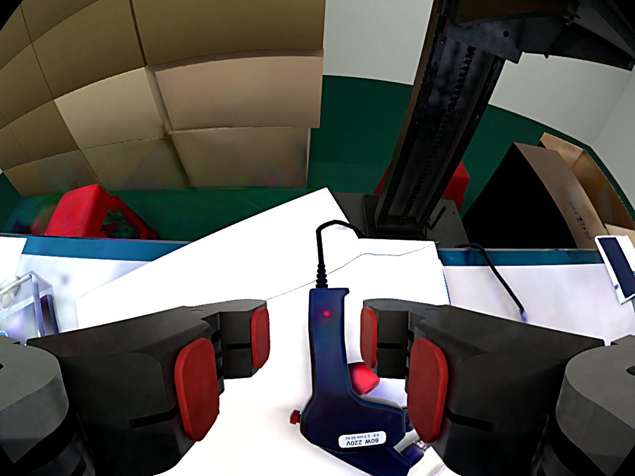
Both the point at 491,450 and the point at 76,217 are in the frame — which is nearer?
the point at 491,450

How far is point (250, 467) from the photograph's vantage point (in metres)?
0.158

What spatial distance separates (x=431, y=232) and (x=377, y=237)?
0.610 feet

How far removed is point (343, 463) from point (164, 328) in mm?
200

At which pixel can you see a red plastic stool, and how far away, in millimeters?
(89, 214), 700 millimeters

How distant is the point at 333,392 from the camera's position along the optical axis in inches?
6.89

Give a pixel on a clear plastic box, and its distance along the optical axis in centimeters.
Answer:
[48,313], 19.6 centimeters

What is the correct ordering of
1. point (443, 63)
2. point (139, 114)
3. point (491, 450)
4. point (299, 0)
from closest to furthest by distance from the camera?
point (491, 450), point (443, 63), point (299, 0), point (139, 114)

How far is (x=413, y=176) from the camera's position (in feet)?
1.896

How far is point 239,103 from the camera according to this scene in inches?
38.38

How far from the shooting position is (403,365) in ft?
0.388

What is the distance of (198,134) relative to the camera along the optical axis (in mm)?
1089

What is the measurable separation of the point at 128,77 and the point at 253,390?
4.102ft

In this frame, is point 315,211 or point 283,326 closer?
point 283,326

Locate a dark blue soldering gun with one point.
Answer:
[346, 421]

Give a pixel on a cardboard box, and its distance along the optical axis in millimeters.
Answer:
(245, 163), 1248 millimeters

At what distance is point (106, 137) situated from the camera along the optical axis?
1.004 m

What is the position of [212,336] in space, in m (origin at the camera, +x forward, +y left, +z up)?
(0.114, 0.051, -0.048)

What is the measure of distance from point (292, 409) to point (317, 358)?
5.9cm

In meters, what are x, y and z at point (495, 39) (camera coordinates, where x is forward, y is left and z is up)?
(0.240, -0.260, 0.291)

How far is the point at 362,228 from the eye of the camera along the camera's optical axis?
2.437 feet
